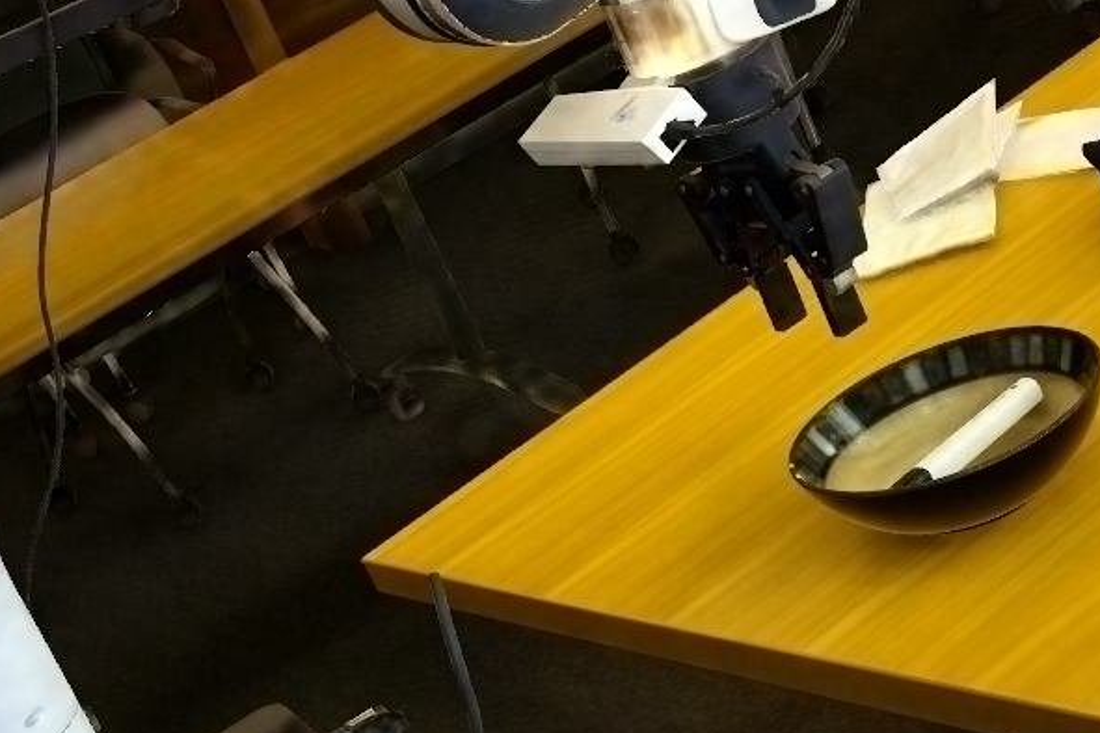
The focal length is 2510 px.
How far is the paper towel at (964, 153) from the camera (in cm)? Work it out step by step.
Real span ≈ 13.7 cm
Edges: (893, 208), (1019, 112)
Apparent span = sqrt((1019 - 893)^2 + (208 - 112)^2) = 158 px
Distance from the camera = focal length * real span / apparent span = 2510 * 13.7 / 158 = 217.6 cm
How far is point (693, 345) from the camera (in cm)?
200.7
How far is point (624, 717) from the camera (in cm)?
312.9
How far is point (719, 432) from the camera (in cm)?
181.7
